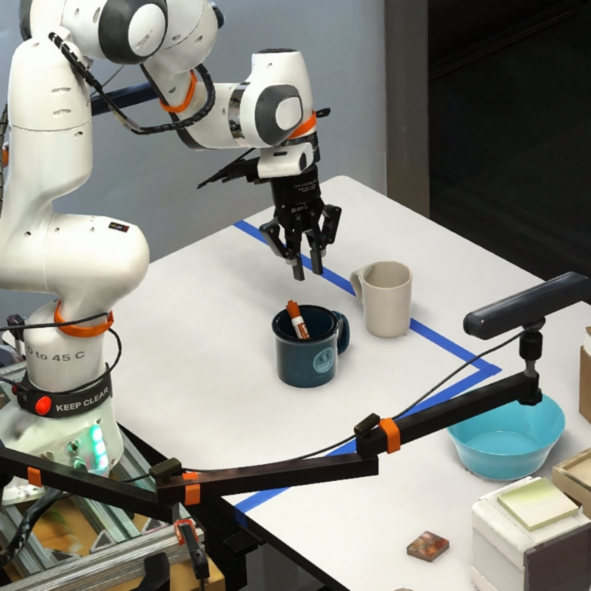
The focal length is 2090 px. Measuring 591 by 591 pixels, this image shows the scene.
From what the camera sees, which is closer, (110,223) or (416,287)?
(110,223)

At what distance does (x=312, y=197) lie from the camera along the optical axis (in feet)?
10.421

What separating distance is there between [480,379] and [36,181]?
0.862 m

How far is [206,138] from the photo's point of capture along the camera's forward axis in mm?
3092

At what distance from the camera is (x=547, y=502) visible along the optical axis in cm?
276.4

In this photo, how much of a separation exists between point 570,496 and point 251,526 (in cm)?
46.1

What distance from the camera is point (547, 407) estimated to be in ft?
10.177

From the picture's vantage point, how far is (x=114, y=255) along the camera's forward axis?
2.776 metres

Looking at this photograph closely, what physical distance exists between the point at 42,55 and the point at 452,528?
88.2cm

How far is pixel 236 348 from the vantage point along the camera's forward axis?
132.07 inches

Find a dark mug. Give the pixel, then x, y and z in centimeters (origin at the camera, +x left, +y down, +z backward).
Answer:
(314, 353), at (-2.9, 8.9, -321.8)

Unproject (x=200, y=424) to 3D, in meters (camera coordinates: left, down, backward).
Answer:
(0.145, 0.196, -3.186)

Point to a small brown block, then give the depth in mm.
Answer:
(426, 545), 2910 mm

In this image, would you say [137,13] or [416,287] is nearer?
[137,13]

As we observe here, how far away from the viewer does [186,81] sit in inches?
120.39

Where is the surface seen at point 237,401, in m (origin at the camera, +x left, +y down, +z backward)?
(0.090, 0.163, -3.233)

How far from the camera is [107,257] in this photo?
2775 millimetres

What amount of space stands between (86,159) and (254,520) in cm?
59.2

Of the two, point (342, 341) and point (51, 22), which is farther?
point (342, 341)
